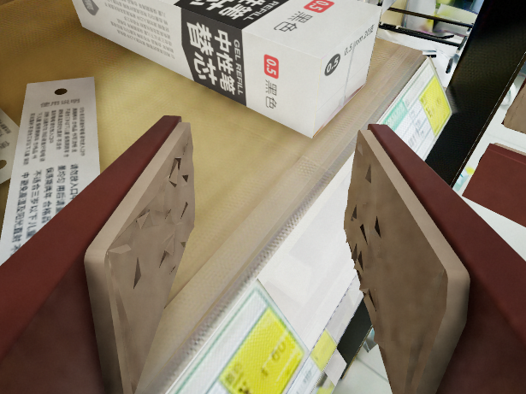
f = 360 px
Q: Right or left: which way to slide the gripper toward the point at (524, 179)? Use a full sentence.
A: In this image, the point at (524, 179) sits on the gripper's right.
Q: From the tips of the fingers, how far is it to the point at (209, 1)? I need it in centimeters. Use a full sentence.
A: The Euclidean distance from the gripper fingertips to the point at (209, 1) is 13.7 centimeters.
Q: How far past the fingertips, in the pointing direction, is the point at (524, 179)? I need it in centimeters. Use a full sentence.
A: The gripper's remaining advance to be level with the point at (524, 179) is 3.7 centimeters.
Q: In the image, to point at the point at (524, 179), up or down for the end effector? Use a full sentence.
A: Pointing the TCP at the point at (524, 179) means moving it in the image down.
